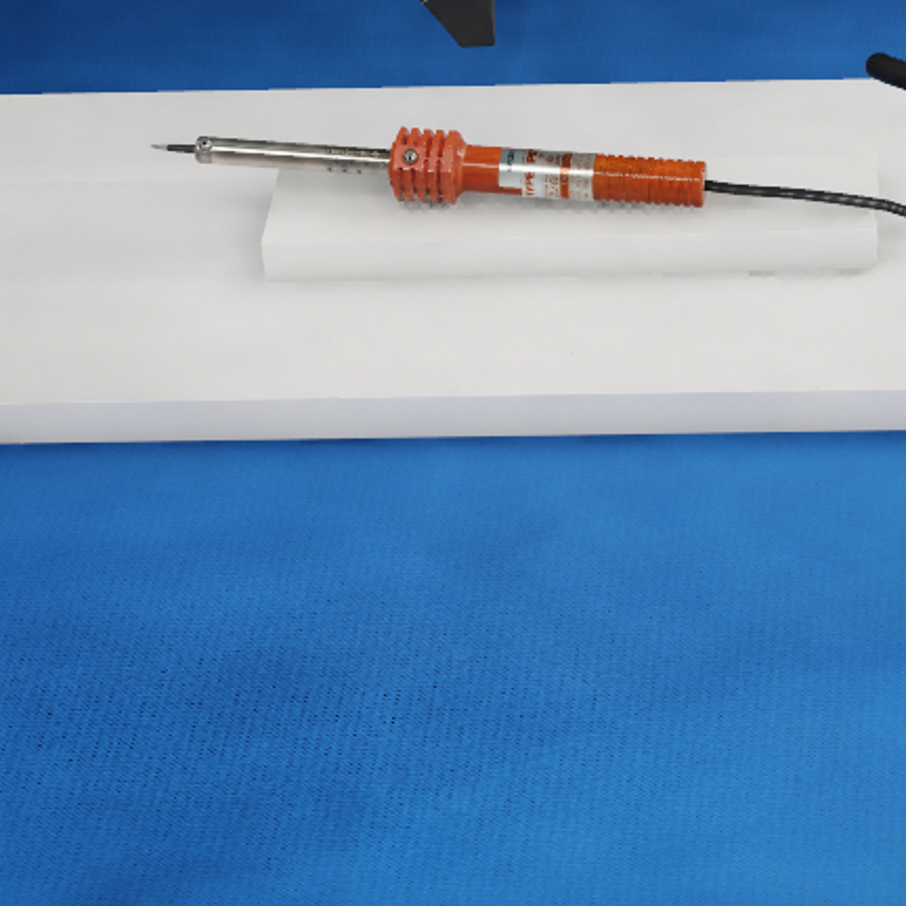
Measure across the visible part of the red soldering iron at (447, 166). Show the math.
Real size ≈ 19.6 cm
Edge pixels: (164, 144), (702, 187)
Apparent size = √((702 - 164)² + (187 - 144)²) = 540 px
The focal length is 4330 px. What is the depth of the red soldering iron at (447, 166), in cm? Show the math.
Depth = focal length × real size / apparent size = 4330 × 19.6 / 540 = 157.2 cm
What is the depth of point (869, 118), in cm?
162.4
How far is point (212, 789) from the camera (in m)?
1.32
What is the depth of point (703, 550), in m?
1.42
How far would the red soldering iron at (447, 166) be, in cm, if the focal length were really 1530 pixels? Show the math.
Depth = focal length × real size / apparent size = 1530 × 19.6 / 540 = 55.5 cm
